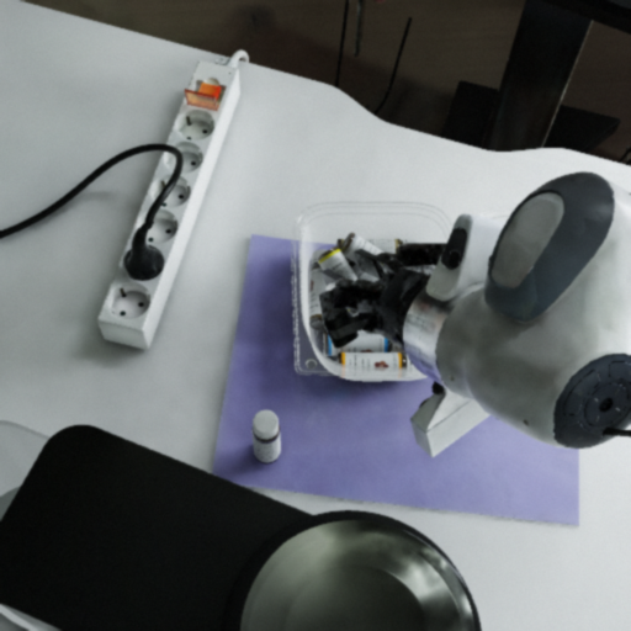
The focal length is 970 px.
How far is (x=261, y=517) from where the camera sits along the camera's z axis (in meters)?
0.556

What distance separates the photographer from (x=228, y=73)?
40.30 inches

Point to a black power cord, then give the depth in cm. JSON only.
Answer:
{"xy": [109, 163], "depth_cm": 96.9}

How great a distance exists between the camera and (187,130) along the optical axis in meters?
1.010

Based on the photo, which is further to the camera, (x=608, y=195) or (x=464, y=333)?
(x=464, y=333)

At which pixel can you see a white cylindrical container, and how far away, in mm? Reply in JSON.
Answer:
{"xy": [268, 451], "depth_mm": 841}

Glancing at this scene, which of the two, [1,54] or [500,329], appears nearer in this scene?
[500,329]

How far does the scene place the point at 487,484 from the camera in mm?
872

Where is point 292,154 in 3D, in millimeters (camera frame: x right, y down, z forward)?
(-24, -170, 1030)

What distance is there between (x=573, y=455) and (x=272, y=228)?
366mm

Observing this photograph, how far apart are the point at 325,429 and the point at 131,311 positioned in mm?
214

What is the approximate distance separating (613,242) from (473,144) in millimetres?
1329

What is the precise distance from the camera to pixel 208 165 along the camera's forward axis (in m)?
0.992

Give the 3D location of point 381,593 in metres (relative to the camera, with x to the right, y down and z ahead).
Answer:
(0.035, 0.149, 0.520)

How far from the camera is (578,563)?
0.844 m

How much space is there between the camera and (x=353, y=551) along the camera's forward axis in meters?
0.534

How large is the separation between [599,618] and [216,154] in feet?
1.897

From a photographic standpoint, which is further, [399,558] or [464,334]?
[464,334]

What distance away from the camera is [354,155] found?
1.031 m
